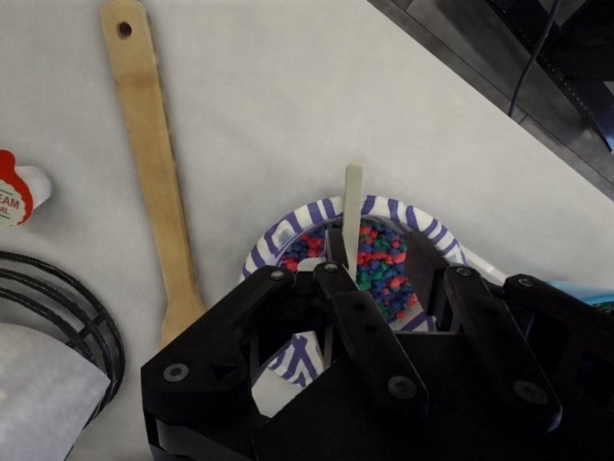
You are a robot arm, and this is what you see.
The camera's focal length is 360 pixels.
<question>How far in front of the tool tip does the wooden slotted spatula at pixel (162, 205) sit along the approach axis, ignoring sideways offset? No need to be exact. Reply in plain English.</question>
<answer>Moving straight along its axis, the tool tip reaches the level of the wooden slotted spatula at pixel (162, 205) after 3 inches.</answer>
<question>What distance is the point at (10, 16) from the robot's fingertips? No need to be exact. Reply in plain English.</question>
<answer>The distance separating the point at (10, 16) from the fingertips is 9 inches.</answer>
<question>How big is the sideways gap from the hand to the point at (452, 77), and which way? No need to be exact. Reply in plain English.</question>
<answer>Laterally, the point at (452, 77) lies away from the gripper tips by 2 inches to the right.</answer>
